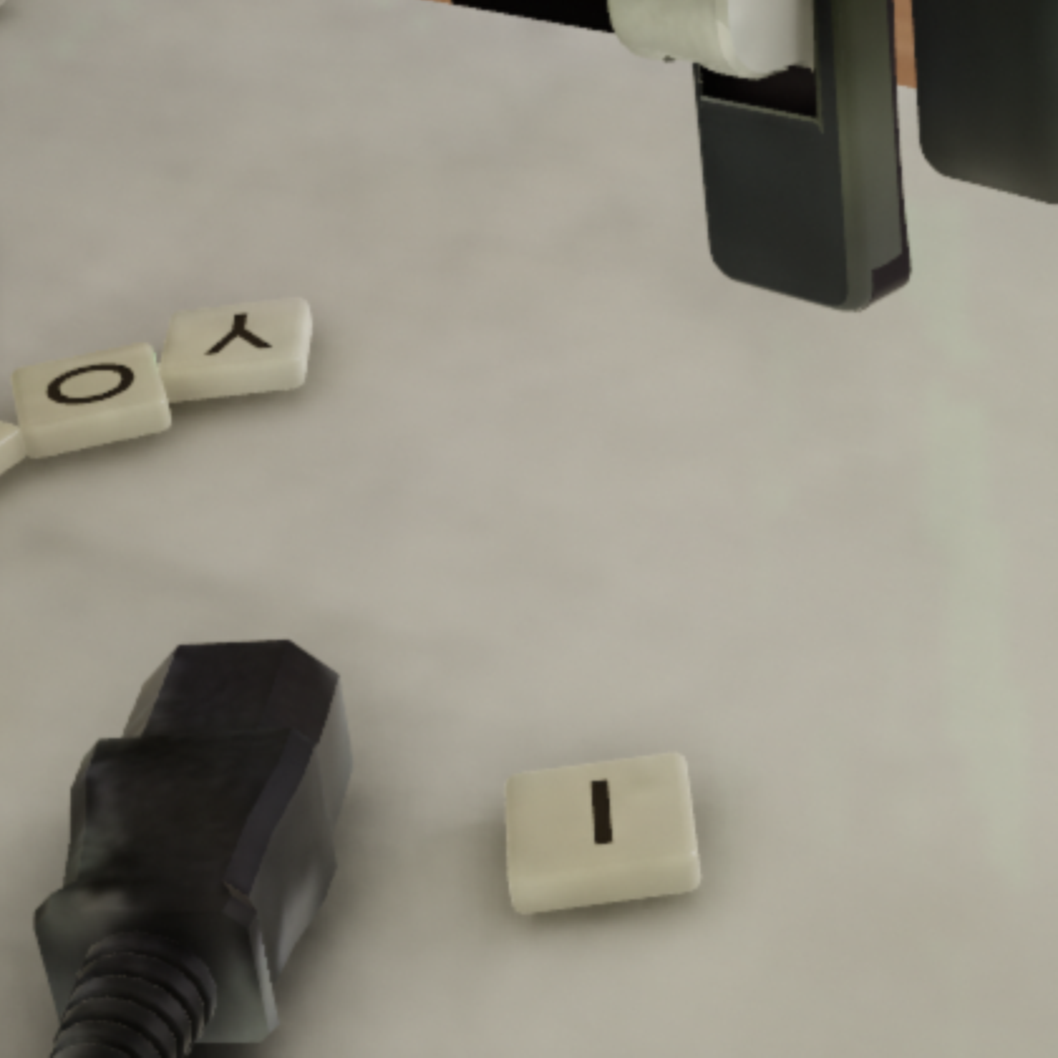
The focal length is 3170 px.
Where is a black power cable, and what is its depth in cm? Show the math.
Position in the image: (253, 782)
Edge pixels: (70, 820), (327, 894)
Size in the image = sqrt((327 - 70)**2 + (894 - 820)**2) = 267 px
Physical size ~ 2.7 cm
Depth = focal length * physical size / size in the image = 3170 * 2.7 / 267 = 32.1 cm
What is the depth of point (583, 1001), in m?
0.301
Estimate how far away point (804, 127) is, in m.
0.300
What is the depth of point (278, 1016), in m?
0.303
